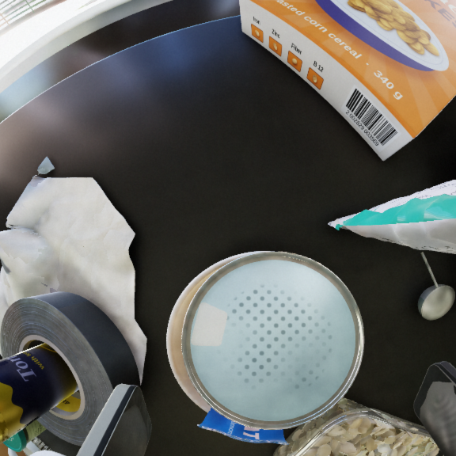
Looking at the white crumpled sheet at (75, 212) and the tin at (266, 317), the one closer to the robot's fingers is the tin.
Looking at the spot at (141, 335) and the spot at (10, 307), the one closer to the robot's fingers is the spot at (141, 335).
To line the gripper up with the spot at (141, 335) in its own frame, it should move 10.5 cm left and 6.5 cm down.
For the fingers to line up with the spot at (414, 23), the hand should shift 15.1 cm right.
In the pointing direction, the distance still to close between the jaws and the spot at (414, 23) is 12.0 cm.
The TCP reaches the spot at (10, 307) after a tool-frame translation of 23.3 cm left, 3.9 cm down and 8.9 cm forward.
